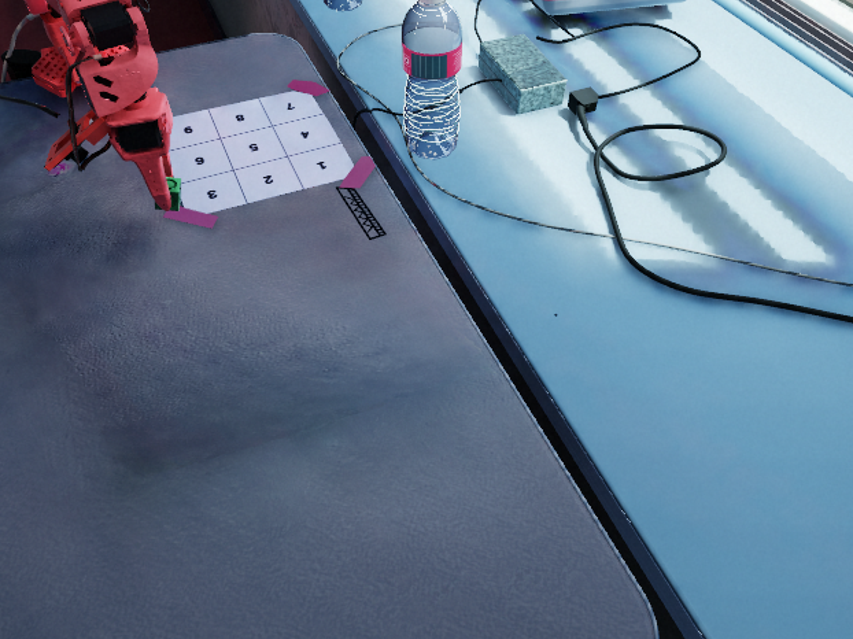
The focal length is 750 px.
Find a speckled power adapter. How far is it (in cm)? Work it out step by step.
Pixel: (546, 82)
Opposite edges: (498, 91), (543, 54)
Apparent size = √((543 − 498)² + (91 − 54)²) = 58 px
True size ≈ 7.5 cm
Distance from the camera = focal length × true size ÷ apparent size = 750 × 7.5 ÷ 58 = 97.0 cm
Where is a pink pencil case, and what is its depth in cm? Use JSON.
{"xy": [556, 4], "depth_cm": 105.2}
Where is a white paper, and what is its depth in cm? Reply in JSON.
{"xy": [248, 144], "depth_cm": 82.5}
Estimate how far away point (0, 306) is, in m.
0.663
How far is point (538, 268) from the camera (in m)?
0.761
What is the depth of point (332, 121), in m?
0.858
